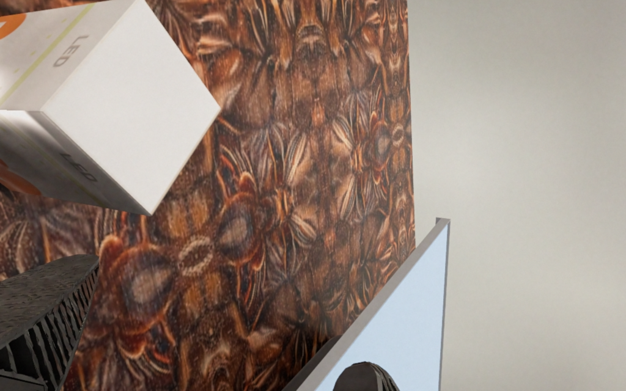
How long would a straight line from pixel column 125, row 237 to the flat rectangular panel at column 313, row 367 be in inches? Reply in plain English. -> The actual distance between pixel column 125, row 237 and the flat rectangular panel at column 313, row 367 is close to 8.2 inches.
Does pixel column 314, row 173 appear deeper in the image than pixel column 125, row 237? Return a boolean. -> true
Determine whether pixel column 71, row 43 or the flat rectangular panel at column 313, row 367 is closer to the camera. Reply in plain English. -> Of pixel column 71, row 43 and the flat rectangular panel at column 313, row 367, nearest the camera position is pixel column 71, row 43.
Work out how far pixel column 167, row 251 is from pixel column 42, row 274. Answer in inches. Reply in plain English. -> The distance of pixel column 167, row 251 from pixel column 42, row 274 is about 5.2 inches.
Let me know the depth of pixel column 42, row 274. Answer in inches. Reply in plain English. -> The camera's distance to pixel column 42, row 274 comes out to 6.3 inches.
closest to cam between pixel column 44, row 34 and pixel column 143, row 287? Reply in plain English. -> Of pixel column 44, row 34 and pixel column 143, row 287, nearest the camera position is pixel column 44, row 34.
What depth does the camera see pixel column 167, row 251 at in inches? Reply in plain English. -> The camera depth at pixel column 167, row 251 is 11.5 inches.
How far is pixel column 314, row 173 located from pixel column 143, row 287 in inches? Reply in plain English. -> The estimated distance from pixel column 143, row 287 to pixel column 314, row 173 is 6.9 inches.
